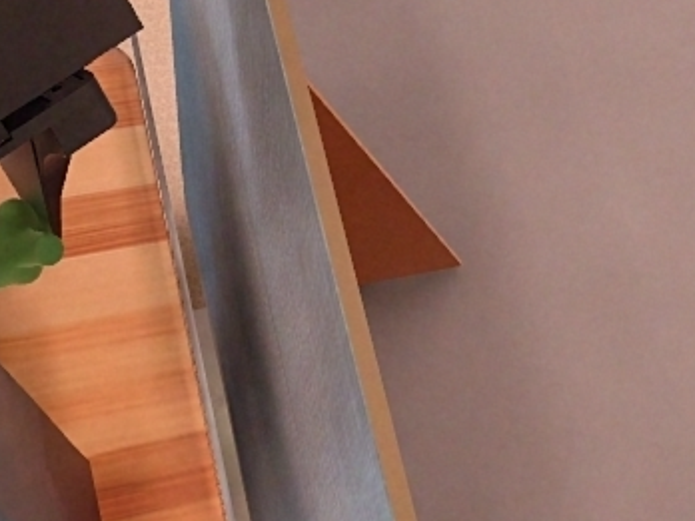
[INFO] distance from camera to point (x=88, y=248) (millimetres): 529
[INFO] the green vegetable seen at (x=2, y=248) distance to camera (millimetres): 450
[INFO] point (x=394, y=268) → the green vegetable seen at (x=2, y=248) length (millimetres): 638
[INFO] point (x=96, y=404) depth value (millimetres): 503
